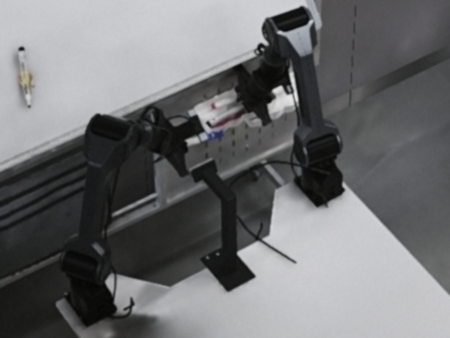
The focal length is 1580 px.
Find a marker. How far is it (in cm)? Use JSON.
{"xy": [27, 83], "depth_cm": 348.1}
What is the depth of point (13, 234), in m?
3.710
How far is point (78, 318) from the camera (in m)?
3.334
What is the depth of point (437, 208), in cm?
445.1
